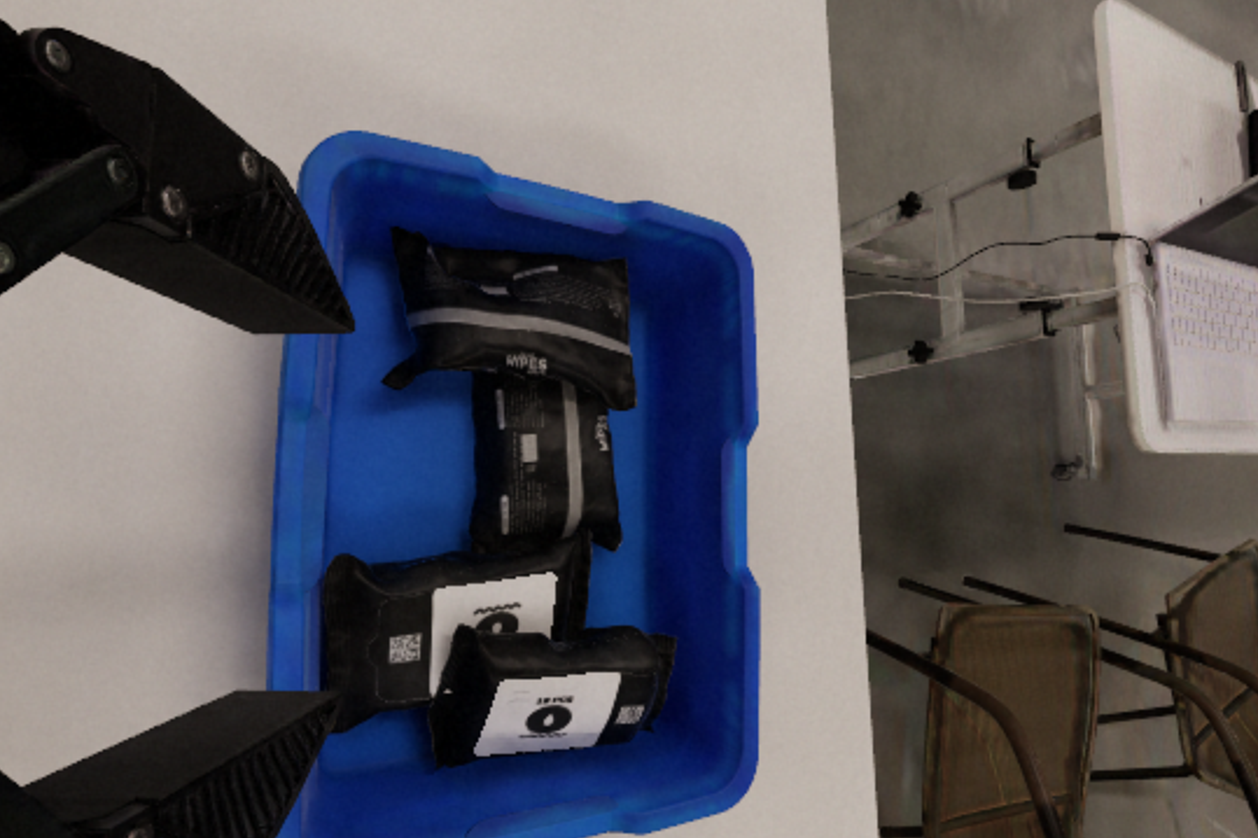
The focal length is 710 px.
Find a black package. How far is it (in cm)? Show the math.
Pixel: (558, 435)
Endpoints: (473, 462), (613, 462)
Apparent size = 613 − 473 = 140 px
True size ≈ 7.6 cm
Distance = focal length × true size / apparent size = 710 × 7.6 / 140 = 38.5 cm
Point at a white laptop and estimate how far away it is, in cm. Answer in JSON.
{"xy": [1240, 374], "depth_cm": 99.1}
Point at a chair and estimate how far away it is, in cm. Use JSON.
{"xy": [997, 713], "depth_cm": 91.7}
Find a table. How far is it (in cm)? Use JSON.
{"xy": [1175, 87], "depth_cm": 98.8}
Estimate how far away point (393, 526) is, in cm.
37.3
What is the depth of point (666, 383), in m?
0.44
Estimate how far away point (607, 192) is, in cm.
45.7
